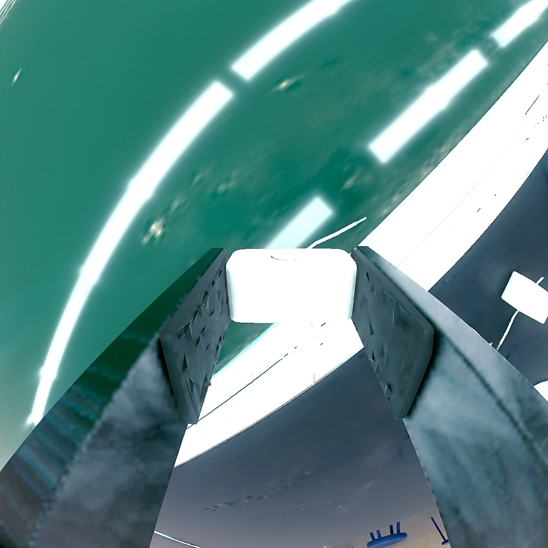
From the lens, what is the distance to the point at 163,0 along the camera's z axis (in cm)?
7.6

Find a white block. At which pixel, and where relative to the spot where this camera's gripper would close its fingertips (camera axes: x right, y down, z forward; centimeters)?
(276, 297), offset (-0.5, 0.4, -1.3)

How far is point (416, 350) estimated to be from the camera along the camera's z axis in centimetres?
4.1

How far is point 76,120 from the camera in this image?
97 millimetres

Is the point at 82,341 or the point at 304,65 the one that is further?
the point at 82,341

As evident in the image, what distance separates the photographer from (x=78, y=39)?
79 mm

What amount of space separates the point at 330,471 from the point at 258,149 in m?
0.24

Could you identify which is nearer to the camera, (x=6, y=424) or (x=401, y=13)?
(x=401, y=13)

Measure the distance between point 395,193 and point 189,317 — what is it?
0.10 meters

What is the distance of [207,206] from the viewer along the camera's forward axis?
0.11 m

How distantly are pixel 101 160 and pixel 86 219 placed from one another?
0.103ft

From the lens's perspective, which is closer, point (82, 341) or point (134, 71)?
point (134, 71)

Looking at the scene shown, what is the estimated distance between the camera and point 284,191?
0.11m

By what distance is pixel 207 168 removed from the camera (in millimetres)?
107

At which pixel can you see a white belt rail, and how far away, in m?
[443,189], 0.103 m

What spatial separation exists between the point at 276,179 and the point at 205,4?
0.315 ft

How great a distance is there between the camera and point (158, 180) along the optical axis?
0.358ft

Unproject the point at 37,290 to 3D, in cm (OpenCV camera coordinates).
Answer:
(-15.7, 1.1, 13.2)

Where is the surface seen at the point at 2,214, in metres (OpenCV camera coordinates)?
(-0.182, -0.040, 0.114)
